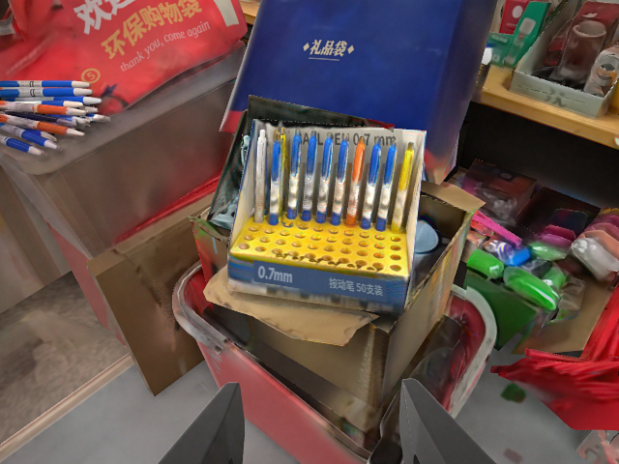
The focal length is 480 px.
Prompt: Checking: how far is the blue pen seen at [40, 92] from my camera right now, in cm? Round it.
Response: 55

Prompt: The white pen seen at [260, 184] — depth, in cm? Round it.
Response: 48

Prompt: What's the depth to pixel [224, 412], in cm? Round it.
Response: 9

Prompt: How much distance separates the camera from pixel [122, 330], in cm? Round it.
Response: 72

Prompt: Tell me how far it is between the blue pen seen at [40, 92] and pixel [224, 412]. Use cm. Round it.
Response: 58

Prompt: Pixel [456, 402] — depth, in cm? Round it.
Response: 57

